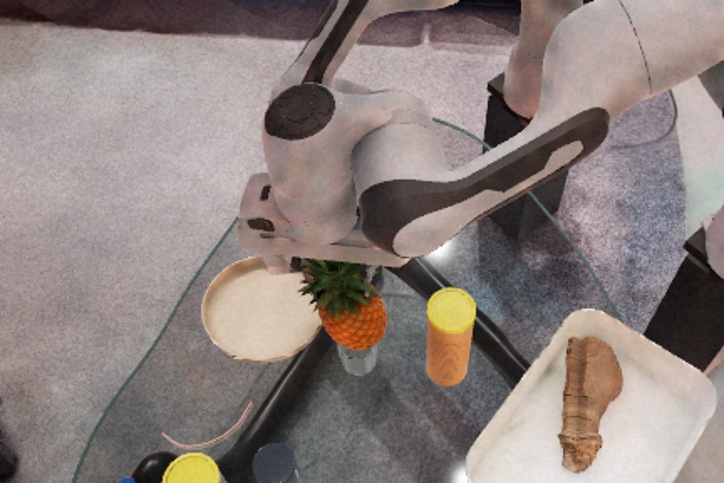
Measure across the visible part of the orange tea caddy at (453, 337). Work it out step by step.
True span ≈ 6.2 cm
Edges: (427, 337), (470, 338)
Span in the image = √((470 - 427)² + (338 - 337)²) = 43 px
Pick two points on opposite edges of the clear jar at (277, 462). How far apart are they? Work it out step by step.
True span ≈ 6.0 cm
Edges: (253, 462), (296, 462)
Span in the image = 296 - 253 = 43 px
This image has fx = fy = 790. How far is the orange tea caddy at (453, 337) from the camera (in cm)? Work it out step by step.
Depth = focal length × true span / span in the image = 790 × 6.2 / 43 = 113.9 cm
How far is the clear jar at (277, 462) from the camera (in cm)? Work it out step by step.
Depth = focal length × true span / span in the image = 790 × 6.0 / 43 = 110.2 cm
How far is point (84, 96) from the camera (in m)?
2.068
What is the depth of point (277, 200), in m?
0.840
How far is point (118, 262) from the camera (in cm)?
179.6
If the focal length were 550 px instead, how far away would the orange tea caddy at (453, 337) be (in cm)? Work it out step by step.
Depth = focal length × true span / span in the image = 550 × 6.2 / 43 = 79.3 cm
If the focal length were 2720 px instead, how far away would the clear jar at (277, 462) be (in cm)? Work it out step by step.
Depth = focal length × true span / span in the image = 2720 × 6.0 / 43 = 379.5 cm
